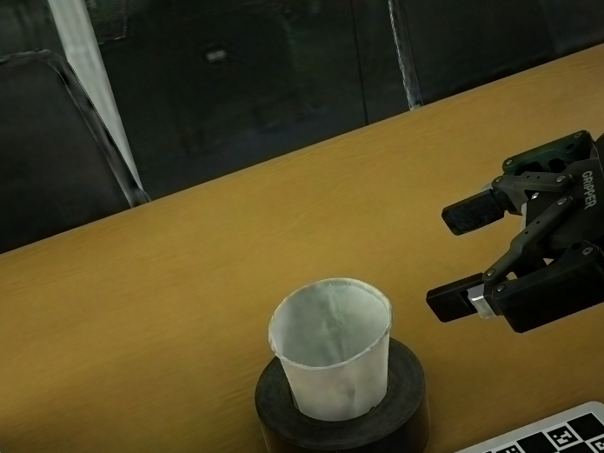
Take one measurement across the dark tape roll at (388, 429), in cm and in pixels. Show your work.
Real size ≈ 12.0 cm
Edges: (263, 433), (428, 404)
Size in pixels = √((428 - 263)² + (433 - 404)²) = 168 px
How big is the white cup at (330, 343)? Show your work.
Real size ≈ 10.4 cm
Edges: (330, 278), (330, 420)
Size in pixels = 420 - 278 = 142 px
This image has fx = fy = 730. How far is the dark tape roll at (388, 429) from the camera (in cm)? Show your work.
Depth = focal length · real size / size in pixels = 730 · 12.0 / 168 = 52.1 cm
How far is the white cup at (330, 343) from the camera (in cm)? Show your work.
Depth = focal length · real size / size in pixels = 730 · 10.4 / 142 = 53.5 cm
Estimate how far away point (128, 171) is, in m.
0.99
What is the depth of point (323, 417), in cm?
51.6
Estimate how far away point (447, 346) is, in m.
0.62
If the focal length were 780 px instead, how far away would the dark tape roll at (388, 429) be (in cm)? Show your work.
Depth = focal length · real size / size in pixels = 780 · 12.0 / 168 = 55.7 cm
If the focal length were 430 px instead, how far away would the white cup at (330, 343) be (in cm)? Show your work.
Depth = focal length · real size / size in pixels = 430 · 10.4 / 142 = 31.5 cm
